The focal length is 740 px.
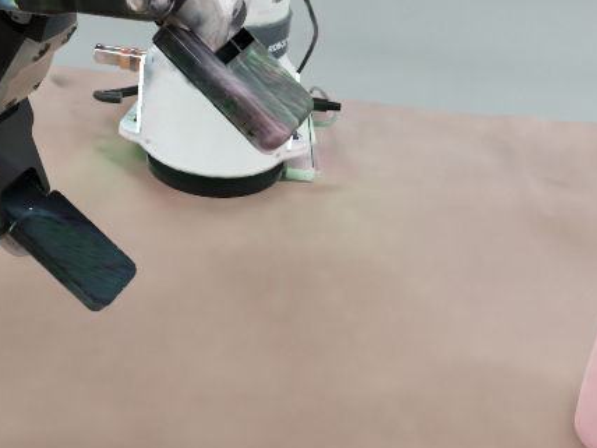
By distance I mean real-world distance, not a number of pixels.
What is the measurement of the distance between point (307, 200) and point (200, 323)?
211mm

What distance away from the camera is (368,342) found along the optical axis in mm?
574

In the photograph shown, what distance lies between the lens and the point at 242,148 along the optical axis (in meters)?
0.684

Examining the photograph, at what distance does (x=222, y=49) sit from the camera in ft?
0.602

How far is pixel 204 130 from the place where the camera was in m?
0.670

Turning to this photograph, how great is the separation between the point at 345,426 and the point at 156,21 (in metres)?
0.385

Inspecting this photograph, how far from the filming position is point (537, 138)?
35.82 inches

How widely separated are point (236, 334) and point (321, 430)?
10.6cm

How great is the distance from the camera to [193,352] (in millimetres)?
538

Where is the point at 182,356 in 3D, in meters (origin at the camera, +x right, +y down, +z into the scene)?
(-0.085, 0.096, 0.533)

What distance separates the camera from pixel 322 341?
56.8 cm

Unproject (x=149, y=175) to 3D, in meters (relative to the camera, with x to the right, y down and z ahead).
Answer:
(-0.146, -0.048, 0.728)

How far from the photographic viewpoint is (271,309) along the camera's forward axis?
59.0 cm

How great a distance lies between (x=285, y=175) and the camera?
2.524 feet

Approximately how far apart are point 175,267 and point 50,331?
0.121 meters

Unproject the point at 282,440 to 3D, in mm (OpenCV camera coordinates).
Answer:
(-11, 143, 484)
